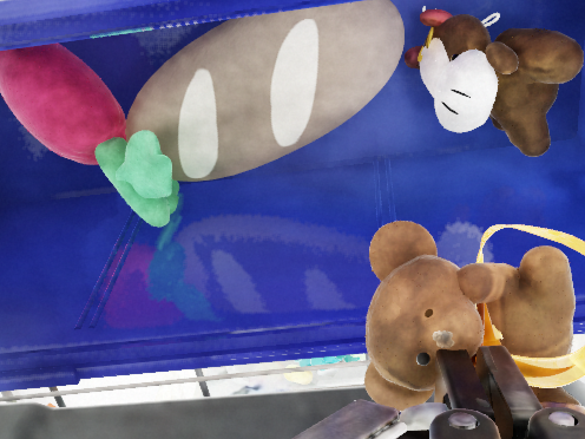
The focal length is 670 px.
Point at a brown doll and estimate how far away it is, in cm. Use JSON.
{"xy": [487, 79], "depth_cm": 26.9}
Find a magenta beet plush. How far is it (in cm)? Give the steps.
Pixel: (60, 113)
Endpoints: (59, 154), (115, 98)
Size in pixels = √((115 − 59)² + (154 − 98)²) = 79 px
Actual size ≈ 3.5 cm
Distance from the camera = focal length × actual size ÷ size in pixels = 670 × 3.5 ÷ 79 = 29.7 cm
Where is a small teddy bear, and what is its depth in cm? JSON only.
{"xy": [433, 315], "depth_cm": 16.6}
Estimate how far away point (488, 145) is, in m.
0.338
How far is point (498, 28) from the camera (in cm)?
30.6
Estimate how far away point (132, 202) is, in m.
0.295
